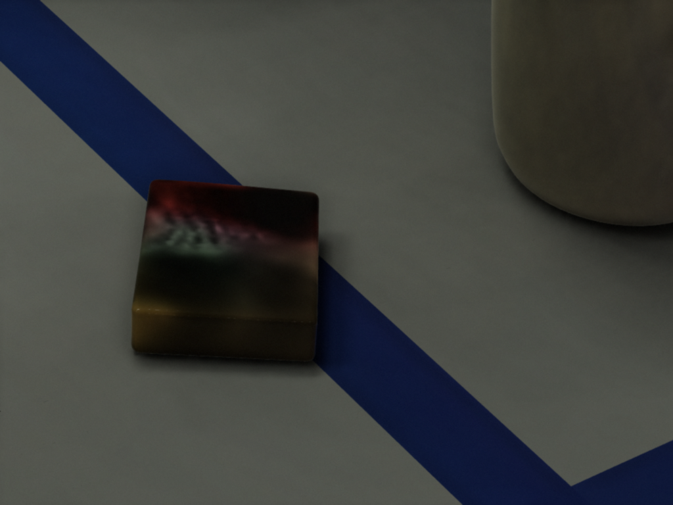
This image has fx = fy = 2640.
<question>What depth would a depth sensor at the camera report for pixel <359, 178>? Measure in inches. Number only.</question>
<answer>25</answer>
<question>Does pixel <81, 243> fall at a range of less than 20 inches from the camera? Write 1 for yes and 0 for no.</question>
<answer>0</answer>
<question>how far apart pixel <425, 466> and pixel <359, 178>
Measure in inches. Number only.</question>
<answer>4</answer>
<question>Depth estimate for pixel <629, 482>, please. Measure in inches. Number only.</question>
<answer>22</answer>
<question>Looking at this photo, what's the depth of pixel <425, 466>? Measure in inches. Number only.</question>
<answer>22</answer>
